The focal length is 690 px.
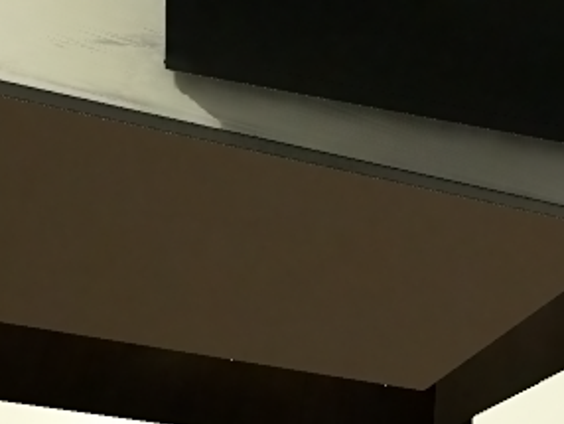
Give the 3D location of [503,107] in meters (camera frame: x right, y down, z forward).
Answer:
(0.251, -0.117, 0.750)

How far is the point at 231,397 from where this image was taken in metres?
1.554

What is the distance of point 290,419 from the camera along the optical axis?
1.550 meters

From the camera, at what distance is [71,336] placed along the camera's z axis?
5.147 feet

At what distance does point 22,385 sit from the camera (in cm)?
151.9

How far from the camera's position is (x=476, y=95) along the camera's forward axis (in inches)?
29.01

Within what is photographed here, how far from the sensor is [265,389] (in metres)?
1.569

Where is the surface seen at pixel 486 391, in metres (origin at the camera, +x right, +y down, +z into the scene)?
(0.387, 0.336, 1.309)

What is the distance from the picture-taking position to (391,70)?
2.346ft

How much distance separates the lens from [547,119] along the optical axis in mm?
760

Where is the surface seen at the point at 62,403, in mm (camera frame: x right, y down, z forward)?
(-417, 366, 1513)

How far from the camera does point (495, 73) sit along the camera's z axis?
69.9 centimetres
